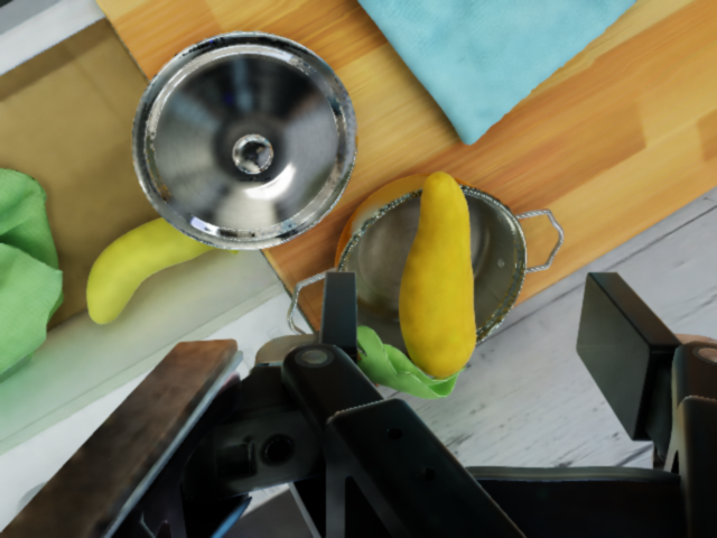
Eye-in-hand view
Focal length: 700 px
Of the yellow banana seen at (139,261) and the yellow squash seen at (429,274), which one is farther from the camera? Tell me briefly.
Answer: The yellow banana, by depth.
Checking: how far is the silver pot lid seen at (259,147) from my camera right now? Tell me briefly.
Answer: Approximately 0.300 meters.
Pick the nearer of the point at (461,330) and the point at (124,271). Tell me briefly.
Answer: I'd say the point at (461,330).
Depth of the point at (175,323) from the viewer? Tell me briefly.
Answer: Maybe 0.378 meters.
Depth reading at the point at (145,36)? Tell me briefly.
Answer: About 0.280 meters.
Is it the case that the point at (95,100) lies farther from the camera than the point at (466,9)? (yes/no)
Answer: Yes.
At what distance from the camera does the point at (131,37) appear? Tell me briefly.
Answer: It's 0.278 meters away.
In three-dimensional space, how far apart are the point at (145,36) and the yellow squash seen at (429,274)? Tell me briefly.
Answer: Somewhere around 0.154 meters.
